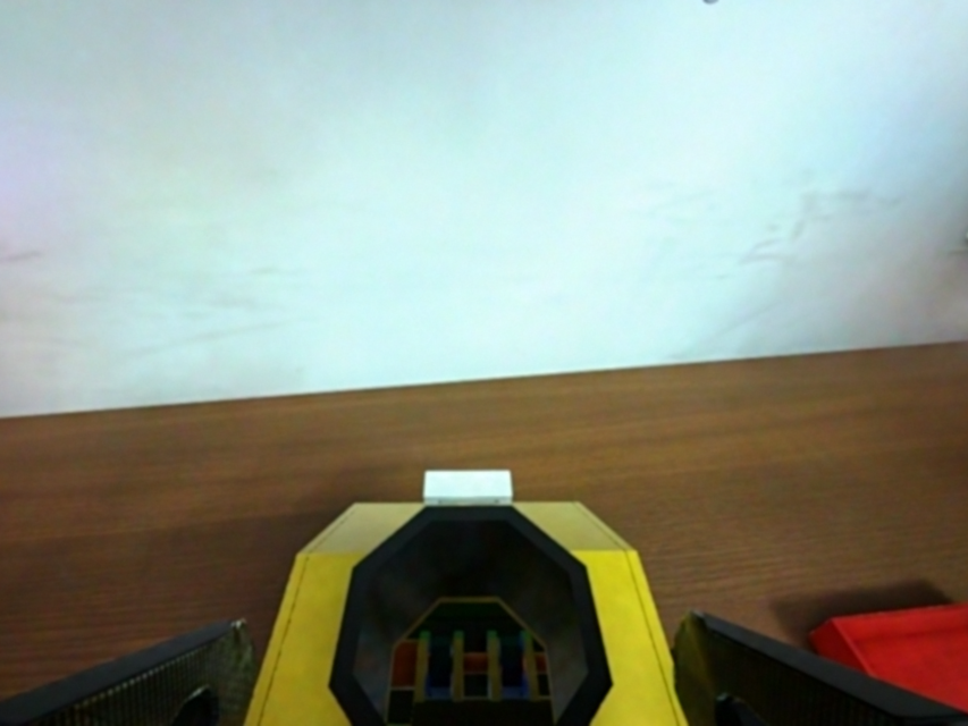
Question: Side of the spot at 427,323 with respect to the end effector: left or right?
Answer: left

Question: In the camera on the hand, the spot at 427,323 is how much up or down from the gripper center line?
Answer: up by 70 millimetres

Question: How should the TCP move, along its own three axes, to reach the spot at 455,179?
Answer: left by 8 millimetres; up by 182 millimetres; forward by 264 millimetres

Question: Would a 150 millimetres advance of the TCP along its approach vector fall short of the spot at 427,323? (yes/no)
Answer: yes

